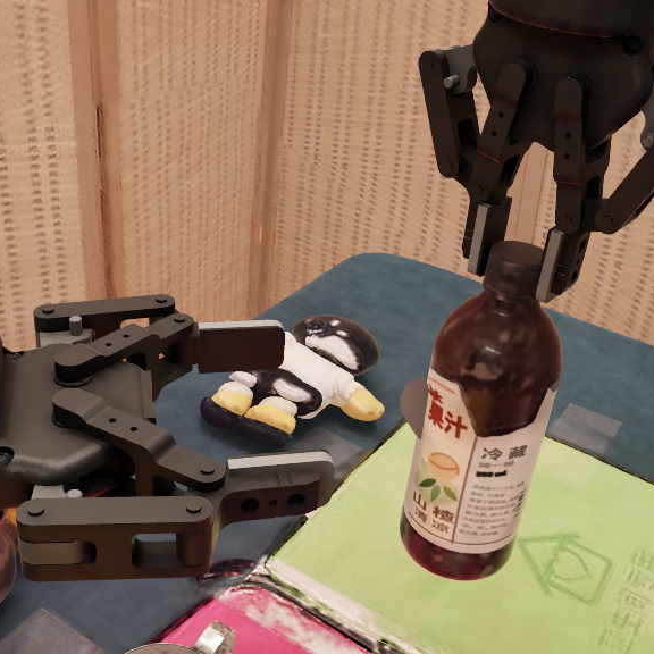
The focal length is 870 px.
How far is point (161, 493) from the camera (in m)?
0.307
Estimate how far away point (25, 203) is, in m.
1.086
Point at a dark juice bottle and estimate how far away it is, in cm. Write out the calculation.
Pixel: (493, 443)
Edge pixels: (404, 416), (539, 452)
Apparent size = √((539 − 404)² + (452 − 416)²) = 140 px
Actual size ≈ 7.3 cm
Distance from the camera = focal length × actual size / apparent size = 870 × 7.3 / 140 = 45.4 cm
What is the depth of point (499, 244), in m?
0.428
